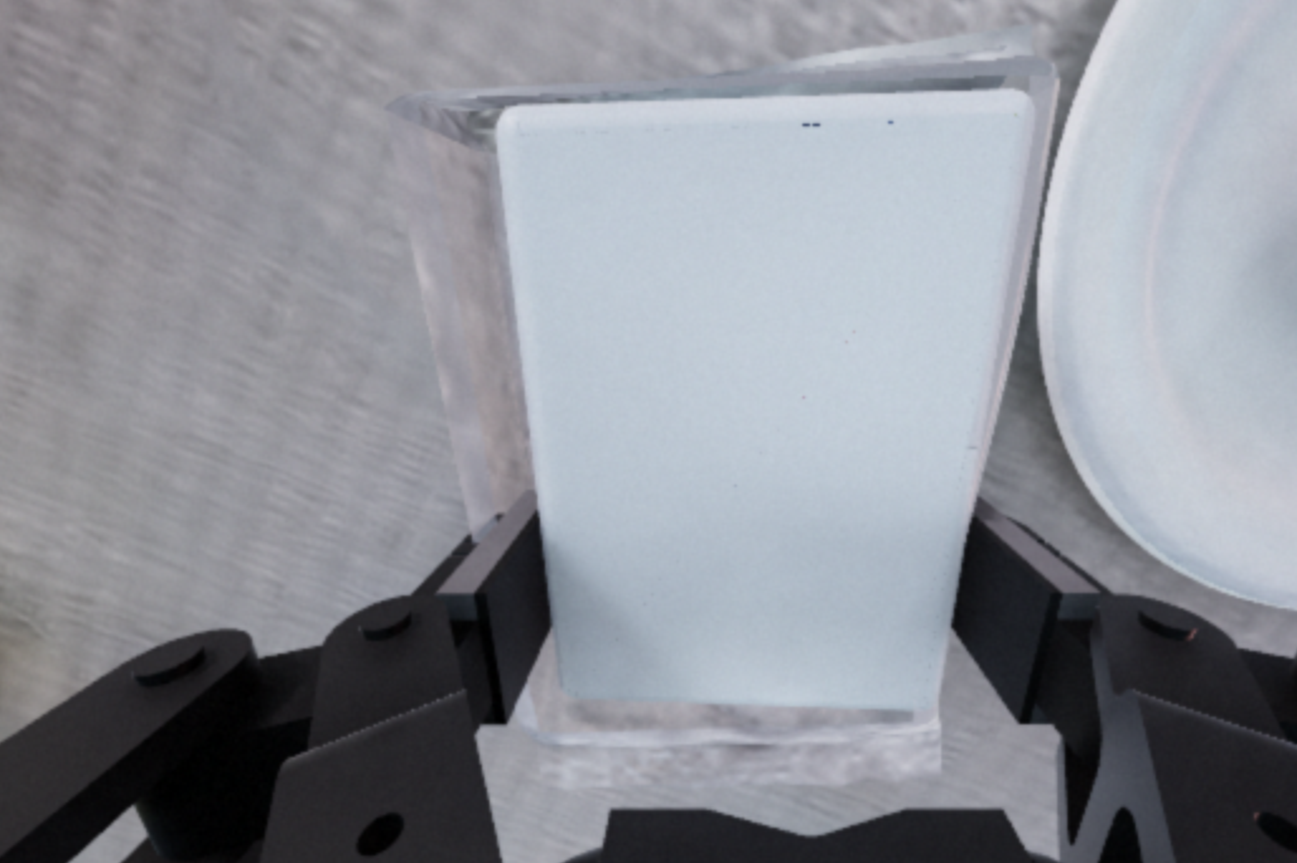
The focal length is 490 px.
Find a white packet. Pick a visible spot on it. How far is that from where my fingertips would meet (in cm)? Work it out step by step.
Where the fingertips would meet: at (745, 528), depth ~ 10.3 cm
White packet: at (740, 354), depth ~ 7.2 cm
Forward = object depth - fingertip depth = 7.2 - 10.3 = -3.1 cm
Right of the fingertips ~ -0.3 cm
Down from the fingertips ~ -3.1 cm
Total distance = sqrt(forward**2 + right**2 + down**2) = sqrt((-3.1)**2 + (-0.3)**2 + (-3.1)**2) = 4.4 cm
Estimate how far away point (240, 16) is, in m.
0.09
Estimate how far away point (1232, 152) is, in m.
0.10
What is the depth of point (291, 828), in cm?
3.0
